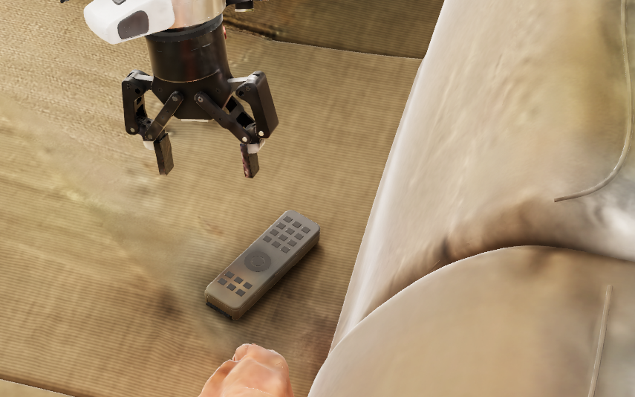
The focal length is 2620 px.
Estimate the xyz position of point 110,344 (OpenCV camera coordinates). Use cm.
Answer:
(-19.6, 13.8, 247.7)

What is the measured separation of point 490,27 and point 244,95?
26.6 centimetres

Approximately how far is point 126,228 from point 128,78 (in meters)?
0.16

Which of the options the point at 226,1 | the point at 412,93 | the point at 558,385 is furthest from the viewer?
the point at 412,93

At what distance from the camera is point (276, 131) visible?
8.795 ft

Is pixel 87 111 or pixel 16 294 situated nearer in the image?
pixel 16 294

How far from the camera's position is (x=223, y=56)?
2.47 m

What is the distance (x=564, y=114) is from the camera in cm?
215.8

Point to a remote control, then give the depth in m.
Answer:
[243, 274], 2.516 m

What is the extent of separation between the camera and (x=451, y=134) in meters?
2.29

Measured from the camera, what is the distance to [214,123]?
8.812 ft

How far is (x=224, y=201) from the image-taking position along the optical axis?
261.0 cm

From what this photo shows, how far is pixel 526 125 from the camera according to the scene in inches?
85.55

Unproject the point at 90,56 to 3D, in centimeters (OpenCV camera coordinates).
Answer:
(-23.9, -14.9, 274.9)

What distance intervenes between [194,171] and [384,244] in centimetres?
36.0

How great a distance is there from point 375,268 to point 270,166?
342 mm

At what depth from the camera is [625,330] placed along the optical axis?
2.00 m

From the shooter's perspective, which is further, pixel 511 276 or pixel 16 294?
pixel 16 294
